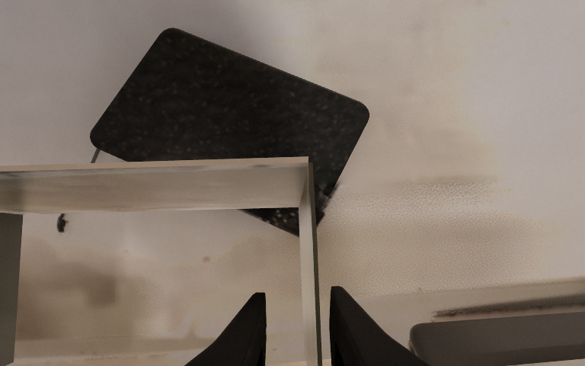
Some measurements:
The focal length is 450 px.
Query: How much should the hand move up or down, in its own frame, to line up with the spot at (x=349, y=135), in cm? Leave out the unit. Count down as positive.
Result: 7.1
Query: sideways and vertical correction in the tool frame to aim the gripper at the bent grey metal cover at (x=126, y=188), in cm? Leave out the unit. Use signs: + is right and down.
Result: -5.5, -2.1
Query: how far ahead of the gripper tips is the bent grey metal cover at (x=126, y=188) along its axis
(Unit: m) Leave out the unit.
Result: 0.032
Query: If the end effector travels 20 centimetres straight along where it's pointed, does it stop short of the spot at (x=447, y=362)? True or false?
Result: false
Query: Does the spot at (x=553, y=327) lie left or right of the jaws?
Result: right
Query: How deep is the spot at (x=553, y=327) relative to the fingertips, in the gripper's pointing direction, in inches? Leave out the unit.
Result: 6.1
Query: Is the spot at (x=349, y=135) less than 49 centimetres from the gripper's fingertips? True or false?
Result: true
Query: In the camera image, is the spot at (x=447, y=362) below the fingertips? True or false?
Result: true
